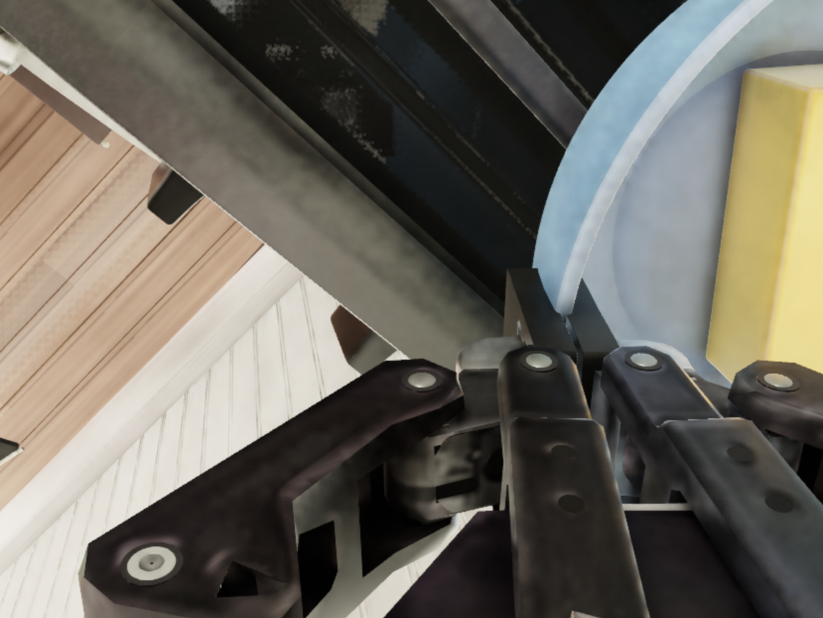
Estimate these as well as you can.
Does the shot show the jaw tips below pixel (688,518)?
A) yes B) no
B)
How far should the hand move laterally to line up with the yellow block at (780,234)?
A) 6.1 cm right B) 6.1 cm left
A)
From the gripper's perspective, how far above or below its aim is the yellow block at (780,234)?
0.8 cm up
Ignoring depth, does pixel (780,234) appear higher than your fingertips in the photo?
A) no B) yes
B)
